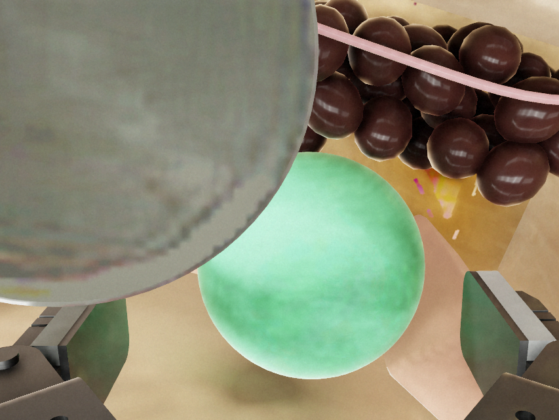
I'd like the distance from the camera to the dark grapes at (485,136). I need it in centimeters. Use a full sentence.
The camera is separated from the dark grapes at (485,136) by 17.8 cm.

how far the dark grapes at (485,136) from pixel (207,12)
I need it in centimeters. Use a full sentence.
Measured in 3D, the distance from the dark grapes at (485,136) to pixel (207,12) is 12.2 cm.

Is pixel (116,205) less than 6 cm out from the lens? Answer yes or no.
No

